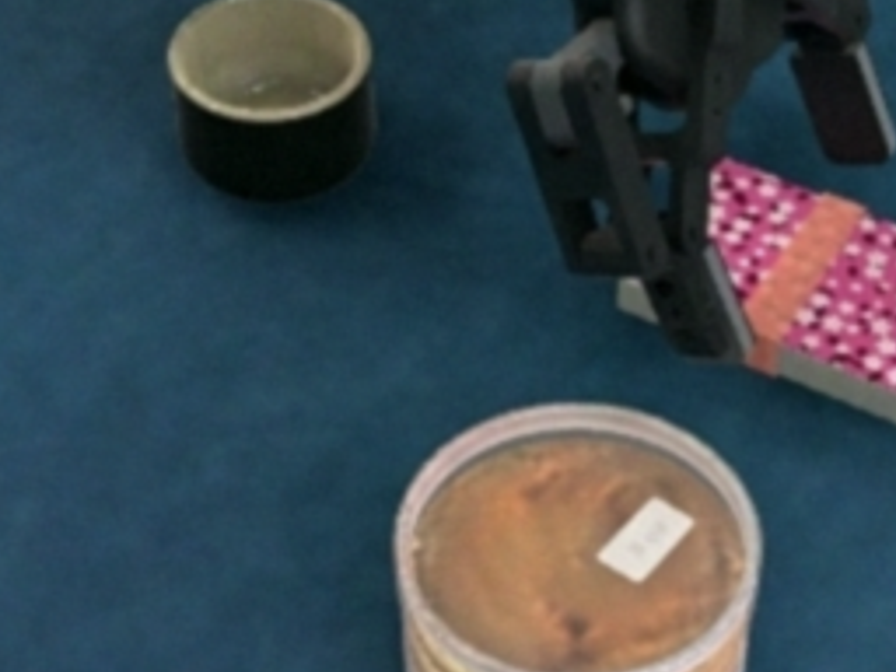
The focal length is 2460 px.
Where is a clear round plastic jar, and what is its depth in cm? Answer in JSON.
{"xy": [554, 593], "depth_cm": 58.0}
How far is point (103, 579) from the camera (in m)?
0.64
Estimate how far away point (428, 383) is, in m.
0.69
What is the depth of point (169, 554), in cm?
64.4
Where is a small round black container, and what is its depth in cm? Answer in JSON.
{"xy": [295, 120], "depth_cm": 69.5}
